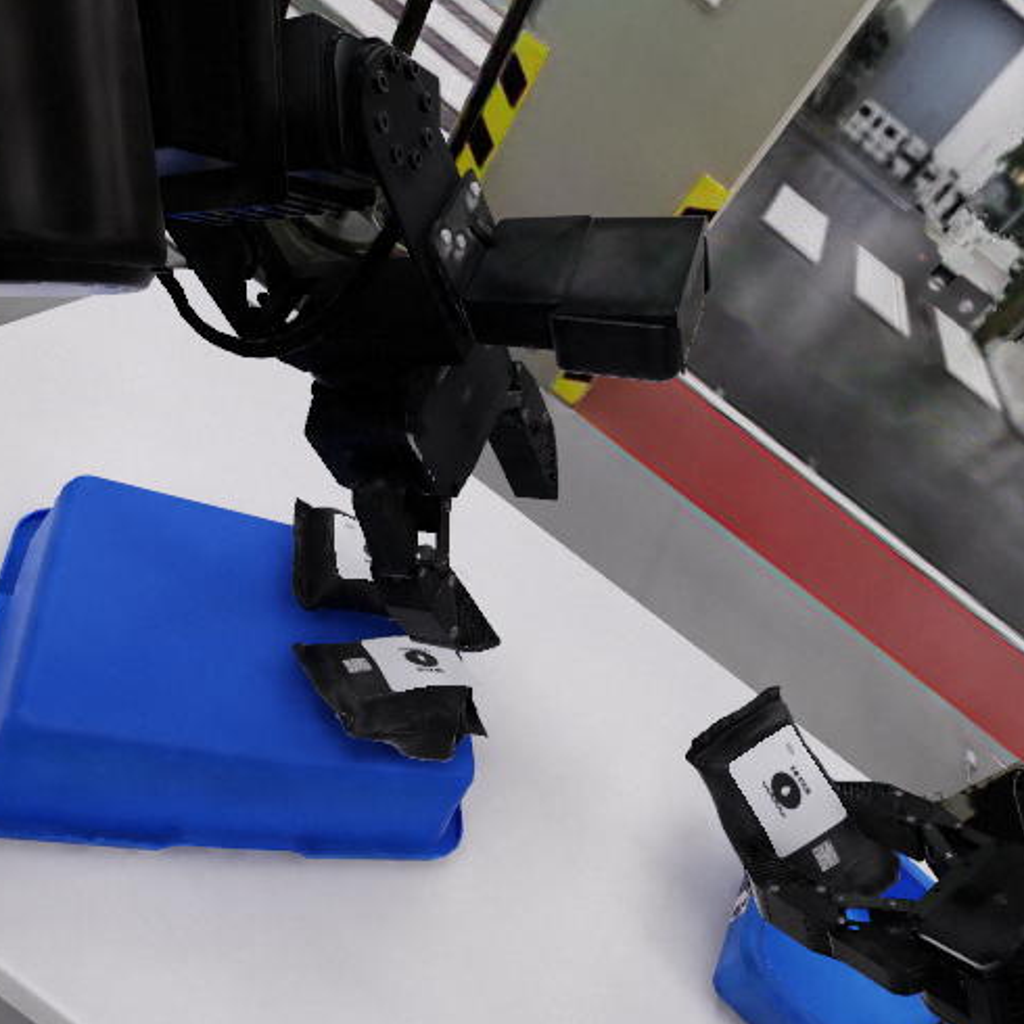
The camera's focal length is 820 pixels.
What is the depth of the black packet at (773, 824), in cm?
51.5
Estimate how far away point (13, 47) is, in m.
0.160
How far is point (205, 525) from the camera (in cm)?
54.6
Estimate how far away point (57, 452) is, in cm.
62.2
